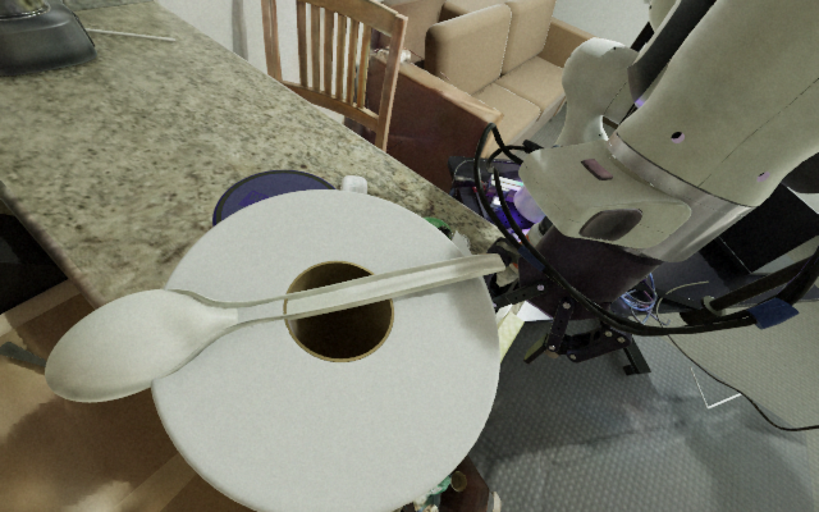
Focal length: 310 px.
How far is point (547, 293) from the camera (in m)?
0.28
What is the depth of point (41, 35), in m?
0.55
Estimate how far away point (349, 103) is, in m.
1.12
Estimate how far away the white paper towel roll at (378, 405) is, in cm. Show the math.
Real size ≈ 10.3 cm
Endpoints: (177, 449), (497, 380)
Size in the image = √((497 - 177)² + (449 - 380)²) = 327 px
Depth = focal length · real size / size in the image = 310 · 10.3 / 327 = 9.8 cm
